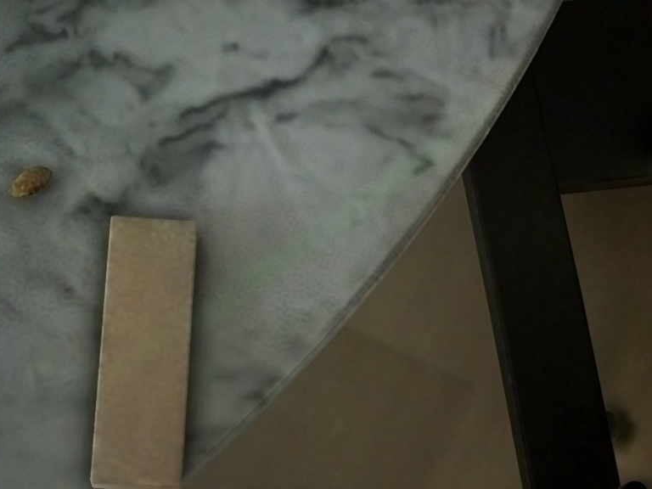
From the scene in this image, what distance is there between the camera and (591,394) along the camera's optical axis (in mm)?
1094

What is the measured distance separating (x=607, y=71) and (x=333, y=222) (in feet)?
2.602

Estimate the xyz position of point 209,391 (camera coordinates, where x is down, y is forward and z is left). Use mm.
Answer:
(43, 409, 34)

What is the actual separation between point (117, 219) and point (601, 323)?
0.868 m

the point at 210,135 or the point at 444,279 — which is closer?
the point at 210,135

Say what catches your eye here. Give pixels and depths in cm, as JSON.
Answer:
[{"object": "wooden block", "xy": [143, 407], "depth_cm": 39.0}]

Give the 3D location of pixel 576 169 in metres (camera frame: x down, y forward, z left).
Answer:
(-0.061, 1.146, -0.203)

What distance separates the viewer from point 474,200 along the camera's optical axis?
1135 millimetres

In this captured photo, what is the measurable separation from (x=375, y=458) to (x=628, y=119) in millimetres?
348

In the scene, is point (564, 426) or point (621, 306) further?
point (621, 306)

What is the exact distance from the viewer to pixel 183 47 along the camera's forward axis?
0.438 meters

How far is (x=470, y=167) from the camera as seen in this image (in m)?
1.136

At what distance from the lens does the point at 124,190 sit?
0.423 m

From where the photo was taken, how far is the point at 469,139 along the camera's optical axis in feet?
1.445

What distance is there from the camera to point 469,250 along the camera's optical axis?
1.220 meters

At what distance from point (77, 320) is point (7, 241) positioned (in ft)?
0.104

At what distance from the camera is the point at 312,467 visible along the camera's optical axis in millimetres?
1152

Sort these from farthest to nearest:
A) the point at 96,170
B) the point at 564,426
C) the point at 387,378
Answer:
the point at 387,378 > the point at 564,426 > the point at 96,170
